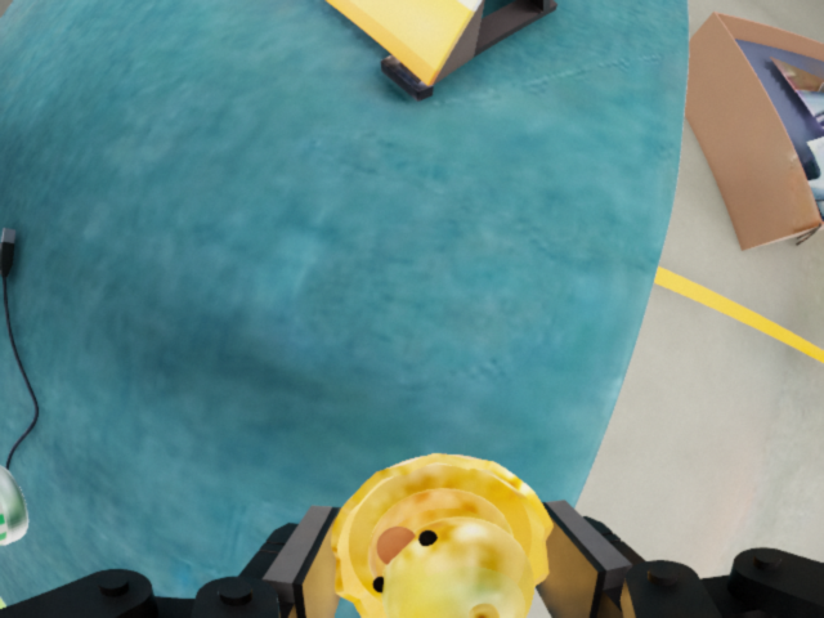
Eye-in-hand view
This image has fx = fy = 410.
Distance from the fingertips to the usb cable: 32.2 centimetres.
